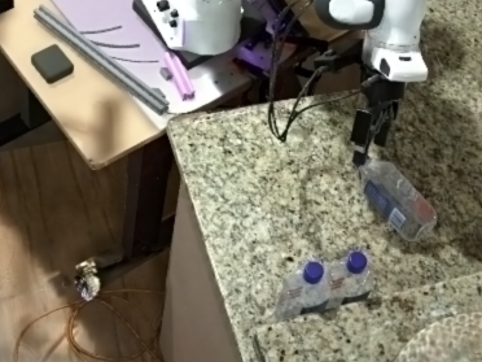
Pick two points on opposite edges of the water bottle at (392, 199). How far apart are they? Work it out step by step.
Actual span ≈ 7.1 cm
Edges: (380, 211), (410, 183)
Apparent span = √((410 - 380)² + (211 - 183)²) = 41 px
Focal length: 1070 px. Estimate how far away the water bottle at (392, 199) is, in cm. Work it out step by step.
Distance = focal length × actual span / apparent span = 1070 × 7.1 / 41 = 185.3 cm
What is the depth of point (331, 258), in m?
1.825
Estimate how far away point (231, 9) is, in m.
2.099
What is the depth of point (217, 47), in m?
2.153
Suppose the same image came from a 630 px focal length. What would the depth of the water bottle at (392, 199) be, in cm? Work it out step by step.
Distance = focal length × actual span / apparent span = 630 × 7.1 / 41 = 109.1 cm
